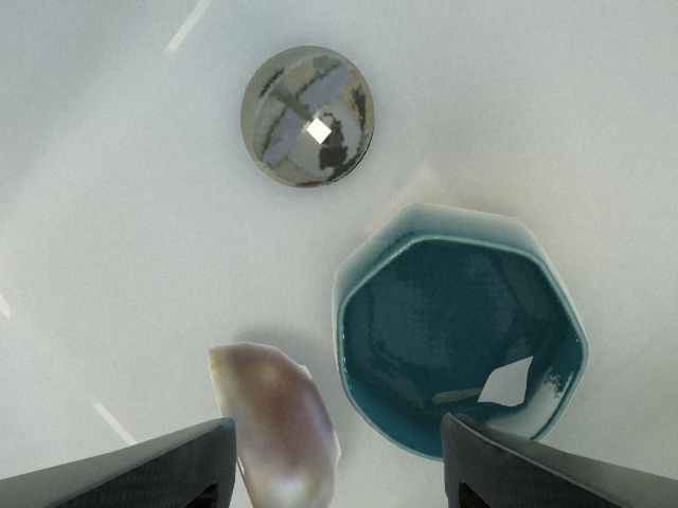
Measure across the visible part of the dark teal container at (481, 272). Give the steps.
Actual size ≈ 8.7 cm
Edge pixels: (334, 352), (573, 301)
Size in pixels = √((573 - 334)² + (352 - 301)²) = 244 px
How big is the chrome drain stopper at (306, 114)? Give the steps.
Actual size ≈ 6.7 cm
Edge pixels: (306, 44), (306, 188)
Size in pixels = 188 - 44 = 144 px
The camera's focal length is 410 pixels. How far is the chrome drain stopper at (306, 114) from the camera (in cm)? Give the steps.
Distance from the camera = focal length · actual size / size in pixels = 410 · 6.7 / 144 = 19.1 cm
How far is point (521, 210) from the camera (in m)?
0.19
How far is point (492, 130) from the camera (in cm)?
19.1
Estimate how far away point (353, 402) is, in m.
0.16
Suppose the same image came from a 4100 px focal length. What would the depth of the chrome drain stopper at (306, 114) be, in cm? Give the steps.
Distance from the camera = focal length · actual size / size in pixels = 4100 · 6.7 / 144 = 190.8 cm
